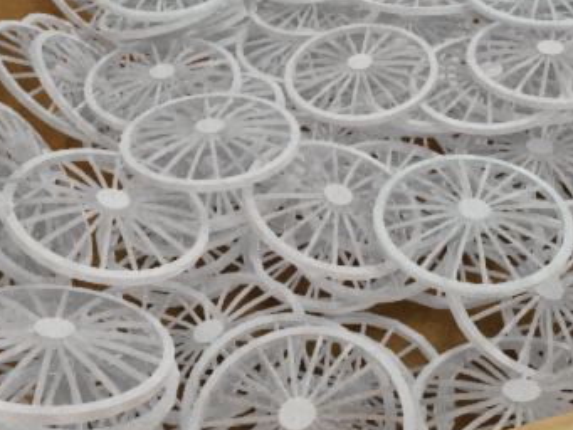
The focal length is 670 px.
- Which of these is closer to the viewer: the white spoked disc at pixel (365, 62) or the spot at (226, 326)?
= spot at (226, 326)
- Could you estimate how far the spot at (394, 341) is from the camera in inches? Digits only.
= 7.2
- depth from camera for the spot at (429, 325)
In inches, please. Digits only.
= 7.4
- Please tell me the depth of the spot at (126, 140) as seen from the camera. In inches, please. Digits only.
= 7.6
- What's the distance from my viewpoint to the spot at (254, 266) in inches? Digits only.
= 7.7
